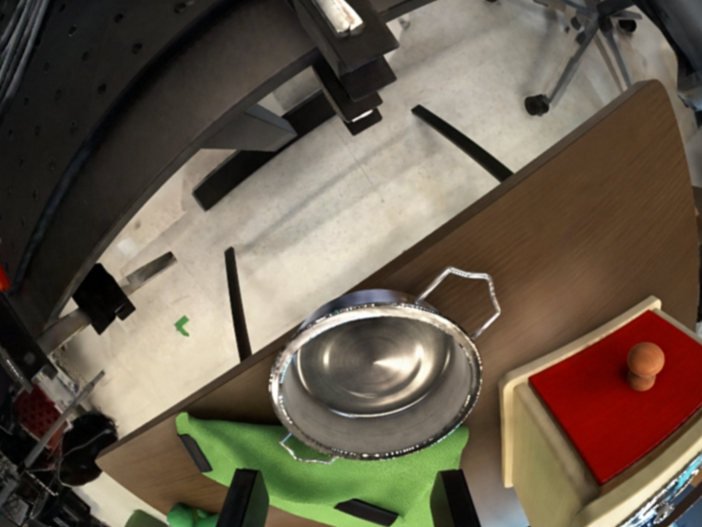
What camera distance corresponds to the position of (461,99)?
0.746 metres

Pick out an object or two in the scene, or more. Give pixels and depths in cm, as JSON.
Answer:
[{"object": "silver pot", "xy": [356, 403], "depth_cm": 17.0}]

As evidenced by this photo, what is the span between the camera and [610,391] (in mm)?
117

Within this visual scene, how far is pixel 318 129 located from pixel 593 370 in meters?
0.799

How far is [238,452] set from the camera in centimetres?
15.1

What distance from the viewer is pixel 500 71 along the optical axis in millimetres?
714

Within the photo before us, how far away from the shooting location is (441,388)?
163mm

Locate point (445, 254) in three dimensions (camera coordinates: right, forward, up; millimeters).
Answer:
(44, 142, 4)

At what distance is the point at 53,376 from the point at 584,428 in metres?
0.324

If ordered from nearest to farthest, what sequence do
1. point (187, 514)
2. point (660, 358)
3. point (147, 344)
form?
point (660, 358) < point (187, 514) < point (147, 344)

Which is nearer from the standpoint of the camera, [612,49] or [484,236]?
[484,236]

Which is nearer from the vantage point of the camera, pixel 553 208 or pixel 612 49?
pixel 553 208

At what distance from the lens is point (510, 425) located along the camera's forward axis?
0.173 meters

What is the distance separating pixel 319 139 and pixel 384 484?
781 millimetres

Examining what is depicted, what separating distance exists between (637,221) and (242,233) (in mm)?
882

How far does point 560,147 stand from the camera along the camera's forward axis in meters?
0.130

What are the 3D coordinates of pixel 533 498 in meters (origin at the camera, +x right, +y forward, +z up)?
(0.126, 0.144, -0.162)

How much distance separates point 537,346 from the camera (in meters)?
0.163
